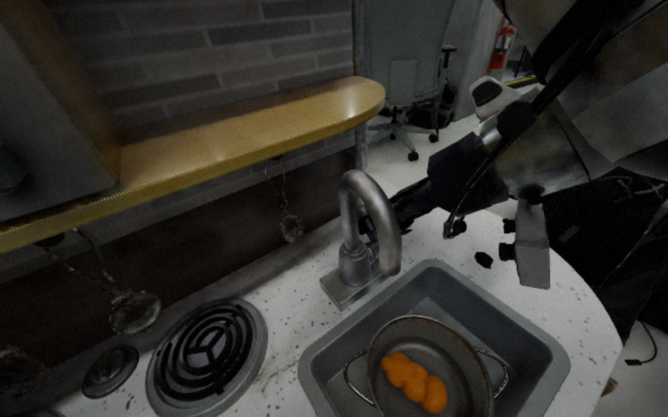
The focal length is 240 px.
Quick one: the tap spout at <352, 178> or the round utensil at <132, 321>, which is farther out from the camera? the round utensil
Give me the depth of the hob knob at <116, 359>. 28.6 centimetres
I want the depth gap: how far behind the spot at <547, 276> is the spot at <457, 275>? 15.8 centimetres
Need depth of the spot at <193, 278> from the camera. 35.3 centimetres
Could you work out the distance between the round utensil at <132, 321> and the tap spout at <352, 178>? 27.8 centimetres
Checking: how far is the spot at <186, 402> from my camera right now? 25.2 centimetres
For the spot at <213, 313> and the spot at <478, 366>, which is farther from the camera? the spot at <213, 313>
